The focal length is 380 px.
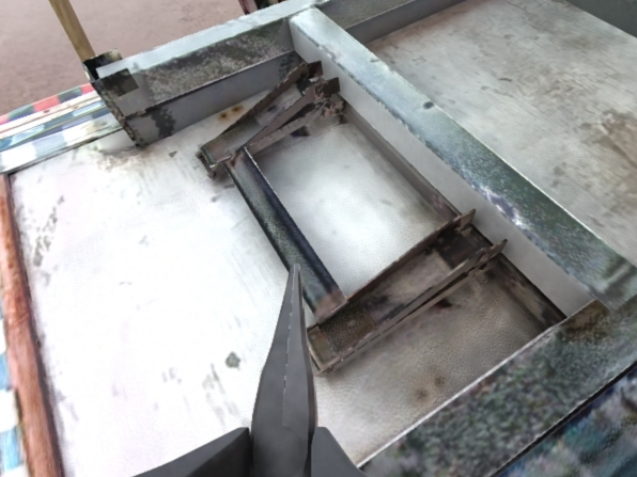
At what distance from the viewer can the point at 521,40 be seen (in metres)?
0.38

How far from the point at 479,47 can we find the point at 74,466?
1.547ft

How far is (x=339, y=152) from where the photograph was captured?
12.76 inches

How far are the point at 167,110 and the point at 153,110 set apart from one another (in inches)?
0.45

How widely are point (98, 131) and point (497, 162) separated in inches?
13.90

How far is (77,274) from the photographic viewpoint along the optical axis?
0.939 ft

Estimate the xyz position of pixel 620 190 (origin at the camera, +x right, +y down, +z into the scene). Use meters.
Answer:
(0.225, -0.036, 0.272)

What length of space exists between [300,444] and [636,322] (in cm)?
16.4

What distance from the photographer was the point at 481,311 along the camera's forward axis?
0.774ft

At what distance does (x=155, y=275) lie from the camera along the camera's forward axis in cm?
27.9

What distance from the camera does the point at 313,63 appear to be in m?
0.32

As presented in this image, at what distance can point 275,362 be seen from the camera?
10.5cm

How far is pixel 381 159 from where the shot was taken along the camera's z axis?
314mm

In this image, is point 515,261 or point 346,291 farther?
point 346,291

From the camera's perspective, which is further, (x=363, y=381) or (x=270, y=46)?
(x=270, y=46)

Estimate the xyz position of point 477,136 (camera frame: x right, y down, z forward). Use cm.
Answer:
(13.5, -8.7, 31.6)

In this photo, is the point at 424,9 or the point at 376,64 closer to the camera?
the point at 376,64
